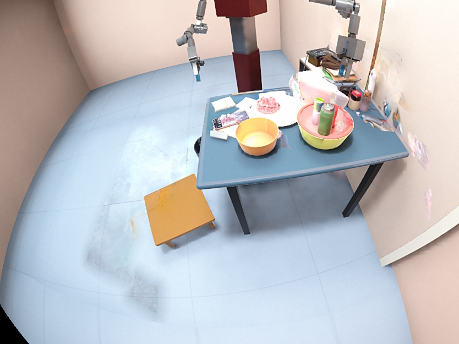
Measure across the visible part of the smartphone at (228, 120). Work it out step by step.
Physical size ≈ 16.8 cm
Opposite edges: (213, 125), (248, 115)
Size in the image = √((248 − 213)² + (125 − 115)²) = 36 px
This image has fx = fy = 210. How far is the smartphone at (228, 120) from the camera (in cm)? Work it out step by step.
Depth = focal length × physical size ÷ size in the image = 210 × 16.8 ÷ 36 = 98.0 cm
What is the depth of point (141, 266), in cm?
114.2
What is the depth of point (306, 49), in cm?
214.7
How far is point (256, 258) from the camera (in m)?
1.176
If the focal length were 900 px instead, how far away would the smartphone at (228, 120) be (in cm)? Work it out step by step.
Depth = focal length × physical size ÷ size in the image = 900 × 16.8 ÷ 36 = 420.0 cm
